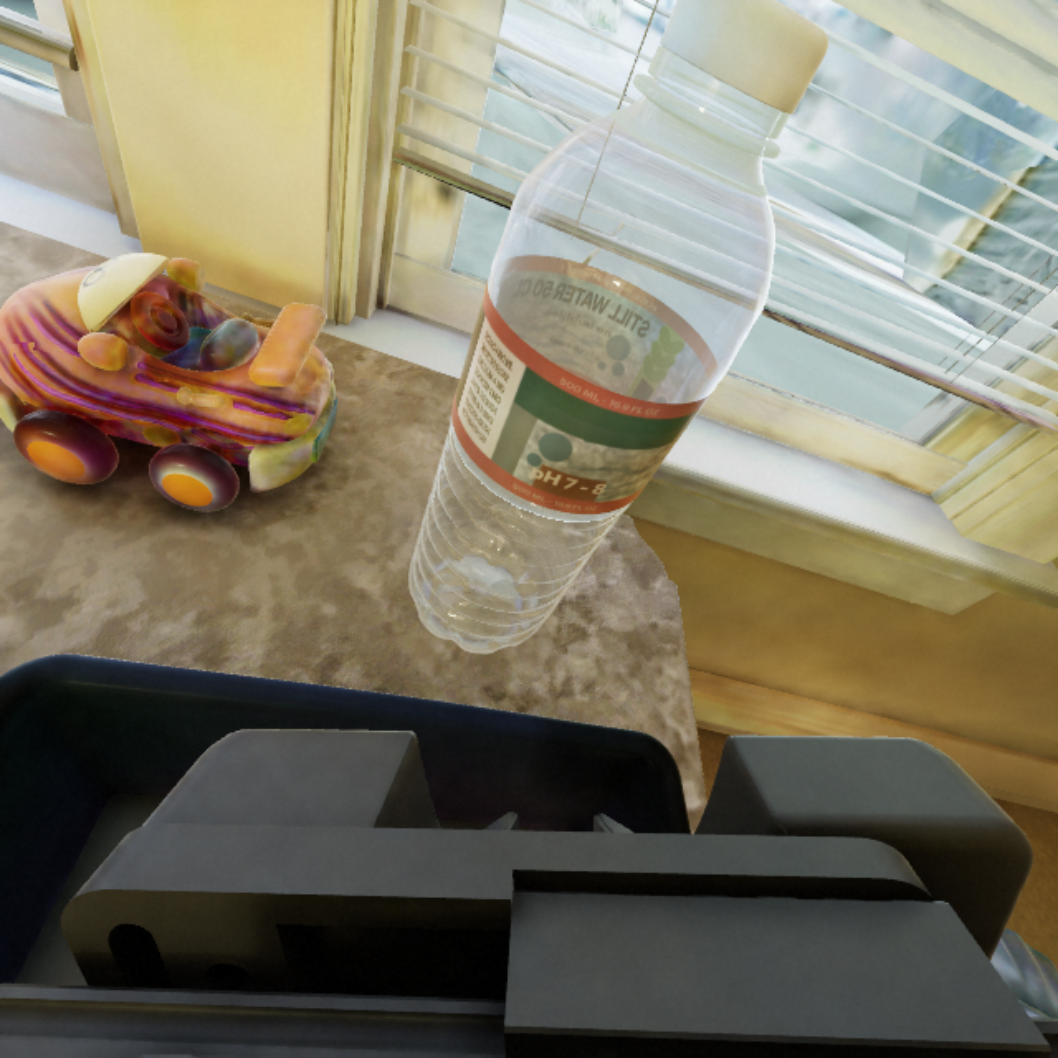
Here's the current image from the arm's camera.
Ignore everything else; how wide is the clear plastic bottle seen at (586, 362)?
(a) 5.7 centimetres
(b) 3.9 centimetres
(a) 5.7 centimetres
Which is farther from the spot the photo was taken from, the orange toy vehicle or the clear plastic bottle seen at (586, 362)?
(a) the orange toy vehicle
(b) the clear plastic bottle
(a) the orange toy vehicle
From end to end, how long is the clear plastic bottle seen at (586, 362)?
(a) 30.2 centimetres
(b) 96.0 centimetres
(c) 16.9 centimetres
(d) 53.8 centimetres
(c) 16.9 centimetres
